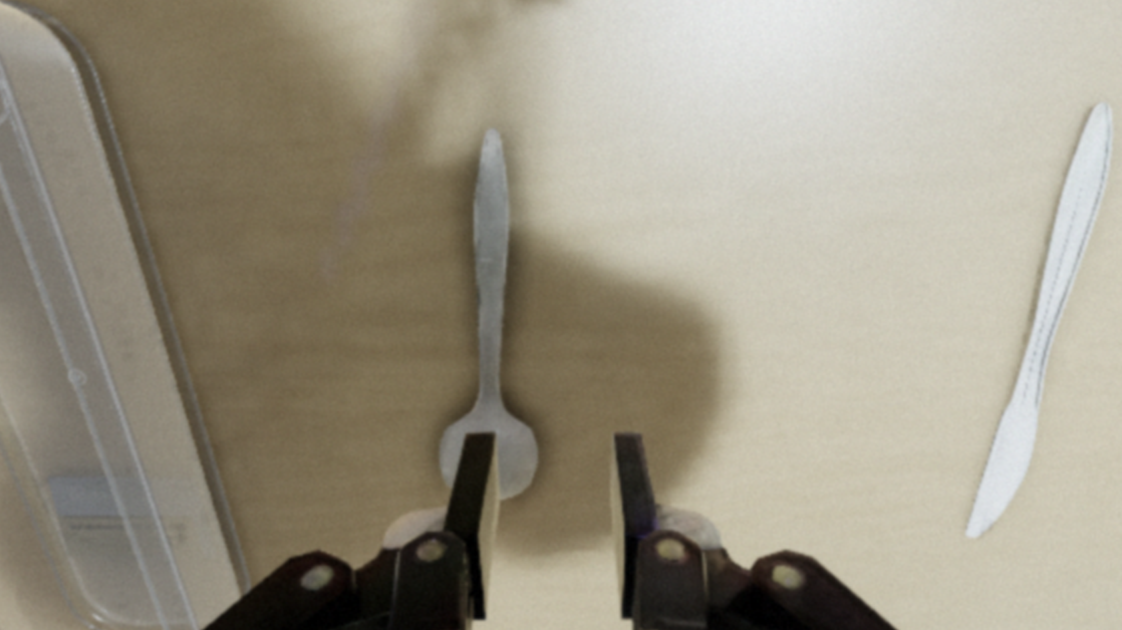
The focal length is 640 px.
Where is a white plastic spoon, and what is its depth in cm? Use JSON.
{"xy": [488, 249], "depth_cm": 20.5}
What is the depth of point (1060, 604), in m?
0.267
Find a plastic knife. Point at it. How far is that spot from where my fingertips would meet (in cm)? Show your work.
Where the fingertips would meet: at (552, 466), depth ≈ 15.9 cm
Plastic knife: at (1098, 121), depth ≈ 19.6 cm
Forward = object depth - fingertip depth = 19.6 - 15.9 = 3.7 cm
Right of the fingertips ≈ 16.7 cm
Down from the fingertips ≈ -9.5 cm
Distance = √(forward² + right² + down²) = √(3.7² + 16.7² + (-9.5)²) = 19.6 cm
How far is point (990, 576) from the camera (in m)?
0.262
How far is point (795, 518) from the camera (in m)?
0.251
